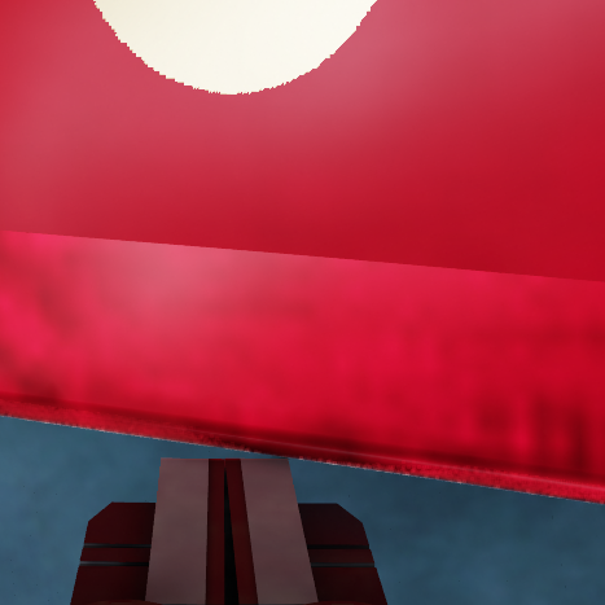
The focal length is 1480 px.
Which is at less depth: point column 394, row 556 or point column 216, row 113? Point column 216, row 113 sits closer.
What's the camera's distance to point column 356, row 472 in centimeters? It's 22.6 cm away.
So how far is point column 544, row 562 from point column 201, row 460 in centimeters? It comes to 8.7 cm.
What's the distance to point column 544, row 562 from the camera position in centimeters? 22.4 cm.
am i right that point column 201, row 460 is further from camera than point column 137, row 482 no
